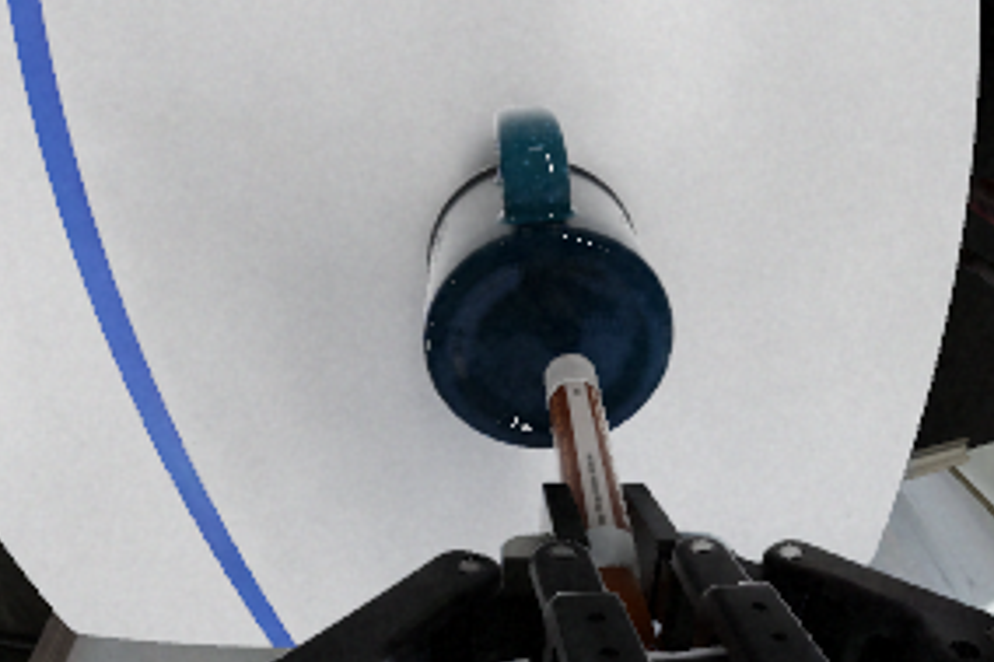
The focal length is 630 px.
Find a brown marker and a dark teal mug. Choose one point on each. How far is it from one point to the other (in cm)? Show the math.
Brown marker: at (582, 408), depth ≈ 18.8 cm
Dark teal mug: at (540, 257), depth ≈ 21.1 cm
Offset in the image plane ≈ 5.0 cm
Depth offset = 21.1 - 18.8 = 2.3 cm
Total distance = √(offset in the image plane² + depth offset²) = √(5.0² + 2.3²) = 5.5 cm
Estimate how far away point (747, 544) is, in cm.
42.6
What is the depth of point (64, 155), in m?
0.27
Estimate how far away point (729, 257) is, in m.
0.31
